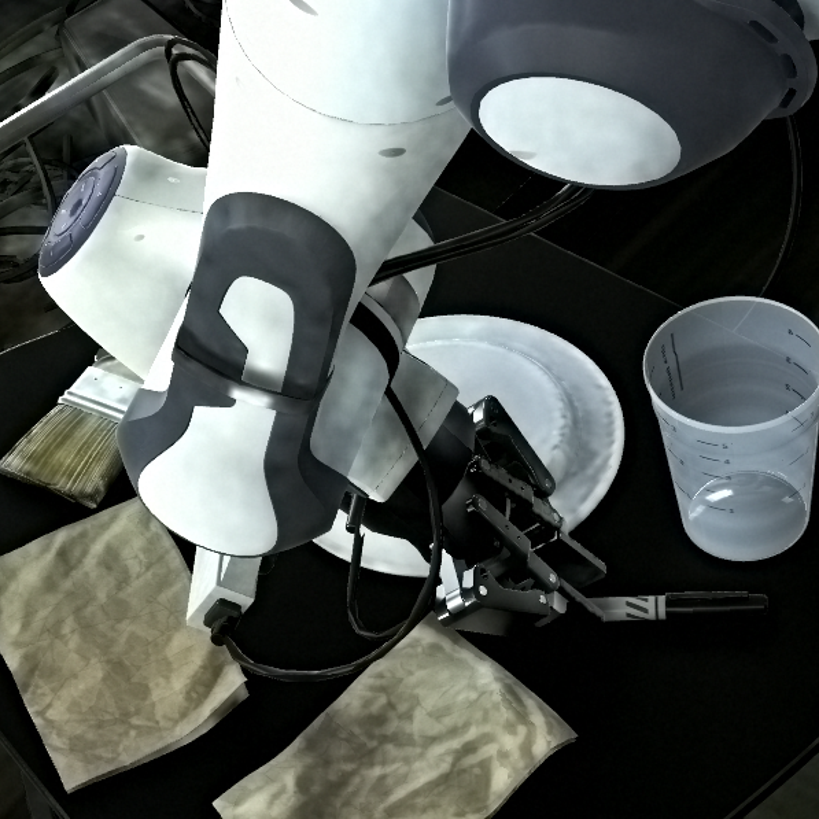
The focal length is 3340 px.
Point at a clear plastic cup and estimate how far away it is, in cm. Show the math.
Location: (749, 505)
Endpoints: (736, 296), (736, 560)
Span in pixels = 560 - 296 = 264 px
Actual span ≈ 13.5 cm
Depth = focal length × actual span / span in pixels = 3340 × 13.5 / 264 = 170.8 cm
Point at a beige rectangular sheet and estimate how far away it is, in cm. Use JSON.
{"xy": [59, 630], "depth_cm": 171.3}
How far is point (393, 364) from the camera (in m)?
1.446
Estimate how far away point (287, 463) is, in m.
1.369
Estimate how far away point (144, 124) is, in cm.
295.0
